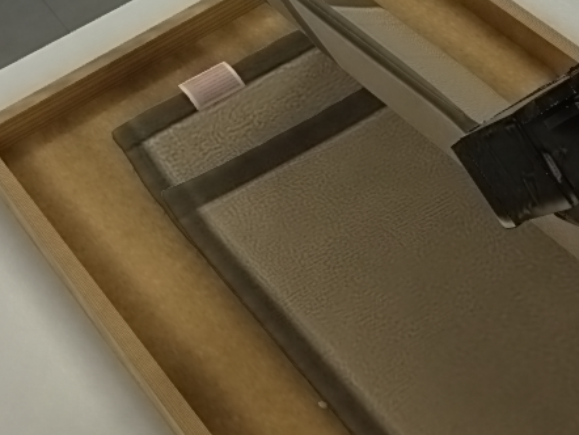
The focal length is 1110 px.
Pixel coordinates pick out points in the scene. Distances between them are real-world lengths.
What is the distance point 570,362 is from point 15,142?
0.938 ft

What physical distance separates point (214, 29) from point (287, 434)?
0.24m

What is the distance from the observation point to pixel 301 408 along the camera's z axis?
44.7cm

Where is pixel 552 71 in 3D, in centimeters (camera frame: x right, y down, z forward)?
(13.0, -7.2, 54.6)

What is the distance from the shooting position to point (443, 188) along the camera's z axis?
0.50 meters

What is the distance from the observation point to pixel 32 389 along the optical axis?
1.554ft

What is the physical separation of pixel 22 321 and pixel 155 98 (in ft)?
0.44

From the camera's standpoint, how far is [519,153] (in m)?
0.26

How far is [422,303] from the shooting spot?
1.526 feet

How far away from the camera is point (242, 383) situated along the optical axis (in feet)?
1.50

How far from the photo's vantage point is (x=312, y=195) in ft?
1.66

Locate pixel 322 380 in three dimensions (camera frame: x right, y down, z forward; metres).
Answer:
(0.013, 0.065, 0.449)

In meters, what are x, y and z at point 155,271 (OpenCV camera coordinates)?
(-0.060, 0.024, 0.495)

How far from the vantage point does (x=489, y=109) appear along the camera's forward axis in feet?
1.66

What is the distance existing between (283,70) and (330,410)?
19.0 cm

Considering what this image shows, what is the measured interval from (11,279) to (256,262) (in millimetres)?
116

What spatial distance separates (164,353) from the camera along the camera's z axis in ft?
1.54
